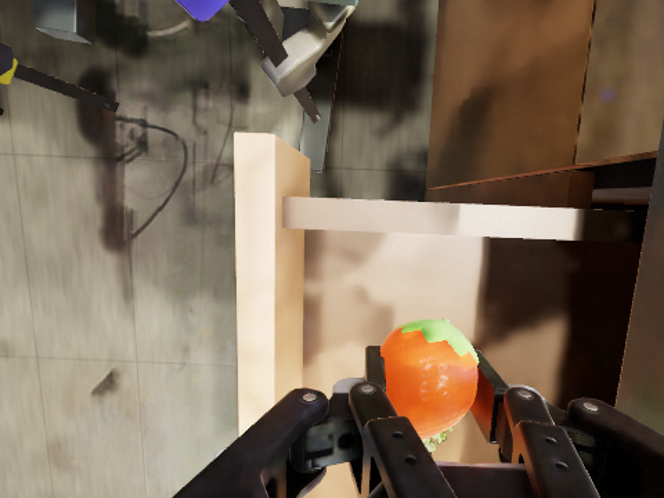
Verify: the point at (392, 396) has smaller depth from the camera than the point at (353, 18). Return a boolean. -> true
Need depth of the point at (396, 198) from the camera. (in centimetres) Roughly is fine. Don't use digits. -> one hundred two centimetres
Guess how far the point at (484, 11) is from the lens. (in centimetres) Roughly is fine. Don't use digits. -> forty-nine centimetres
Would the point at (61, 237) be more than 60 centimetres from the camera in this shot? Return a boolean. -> true
